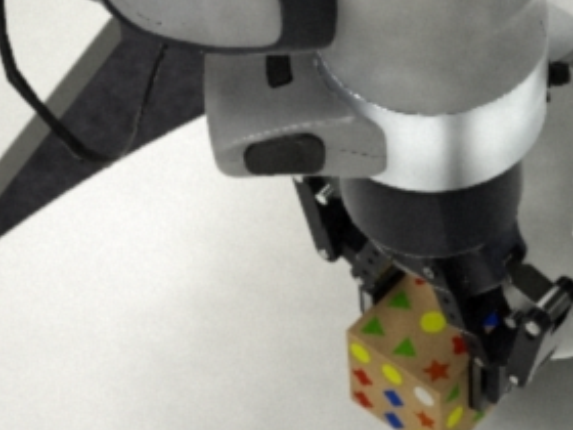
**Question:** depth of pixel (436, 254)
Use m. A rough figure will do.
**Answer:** ~1.04 m

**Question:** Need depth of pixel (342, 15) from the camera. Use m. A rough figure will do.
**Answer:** ~0.93 m

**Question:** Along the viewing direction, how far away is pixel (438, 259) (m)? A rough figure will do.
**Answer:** ~1.07 m

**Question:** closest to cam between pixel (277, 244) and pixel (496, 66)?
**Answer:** pixel (496, 66)

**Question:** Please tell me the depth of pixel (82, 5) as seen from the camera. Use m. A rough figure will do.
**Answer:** ~1.42 m

